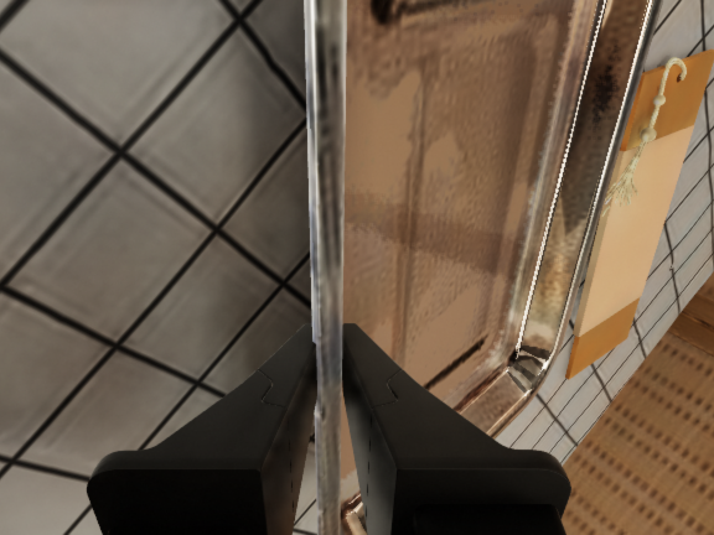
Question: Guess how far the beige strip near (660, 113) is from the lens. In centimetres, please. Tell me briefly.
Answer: It's roughly 29.7 centimetres from the lens.

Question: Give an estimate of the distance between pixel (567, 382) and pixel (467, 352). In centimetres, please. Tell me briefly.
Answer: That's roughly 17.7 centimetres.

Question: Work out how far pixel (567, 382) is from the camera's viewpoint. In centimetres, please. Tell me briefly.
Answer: About 40.4 centimetres from the camera.

